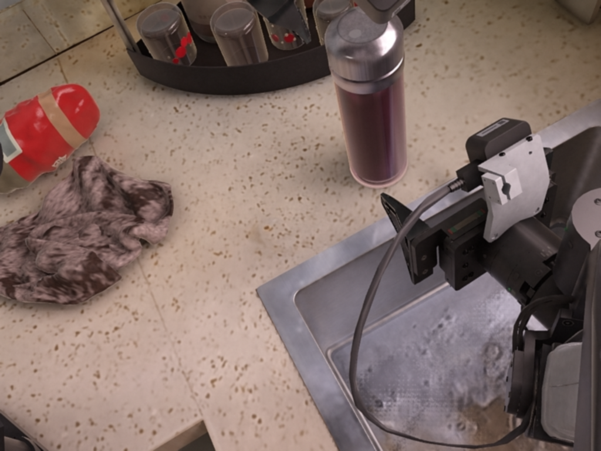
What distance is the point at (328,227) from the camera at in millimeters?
584 millimeters

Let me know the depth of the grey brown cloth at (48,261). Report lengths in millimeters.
588 millimeters

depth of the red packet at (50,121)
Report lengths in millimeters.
640 millimeters

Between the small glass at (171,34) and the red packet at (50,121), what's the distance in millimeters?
169 millimeters

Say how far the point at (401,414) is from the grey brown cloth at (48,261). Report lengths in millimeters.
417 millimeters

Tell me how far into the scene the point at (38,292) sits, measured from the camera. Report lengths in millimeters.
577 millimeters

